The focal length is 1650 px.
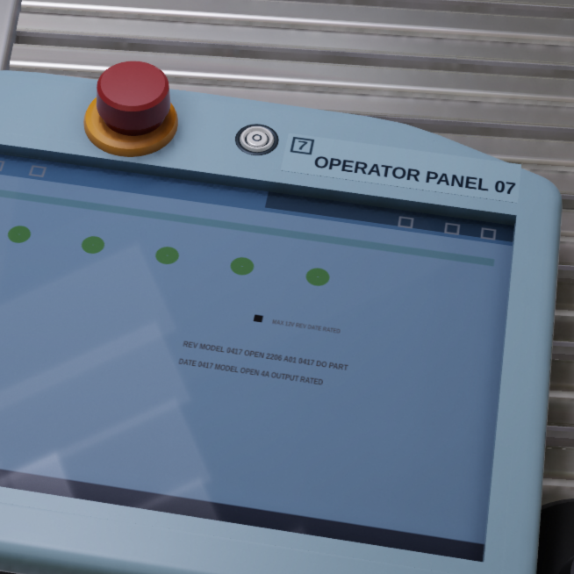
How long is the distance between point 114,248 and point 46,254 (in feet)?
0.086

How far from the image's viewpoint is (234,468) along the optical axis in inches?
22.48

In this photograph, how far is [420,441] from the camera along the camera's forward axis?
581mm

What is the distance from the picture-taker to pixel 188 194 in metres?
0.651

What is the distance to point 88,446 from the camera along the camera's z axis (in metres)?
0.574

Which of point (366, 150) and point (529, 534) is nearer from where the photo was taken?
point (529, 534)

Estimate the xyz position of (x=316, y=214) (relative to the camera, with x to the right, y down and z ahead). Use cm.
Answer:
(1.2, -2.8, 64.7)

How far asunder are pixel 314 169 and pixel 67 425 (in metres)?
0.150

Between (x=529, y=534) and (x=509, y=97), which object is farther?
(x=509, y=97)

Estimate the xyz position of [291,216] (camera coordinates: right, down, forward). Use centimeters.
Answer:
(0.2, -2.8, 64.6)

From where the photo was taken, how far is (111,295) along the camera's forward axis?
2.026 feet

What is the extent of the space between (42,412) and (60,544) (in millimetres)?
59

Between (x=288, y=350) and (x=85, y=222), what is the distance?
0.326 ft

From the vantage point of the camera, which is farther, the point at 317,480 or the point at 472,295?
the point at 472,295

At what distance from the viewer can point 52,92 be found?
0.676 meters

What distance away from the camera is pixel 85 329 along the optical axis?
60.7 centimetres

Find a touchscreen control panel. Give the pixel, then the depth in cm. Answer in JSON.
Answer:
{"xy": [333, 395], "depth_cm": 59.2}

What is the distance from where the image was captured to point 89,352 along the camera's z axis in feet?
1.970
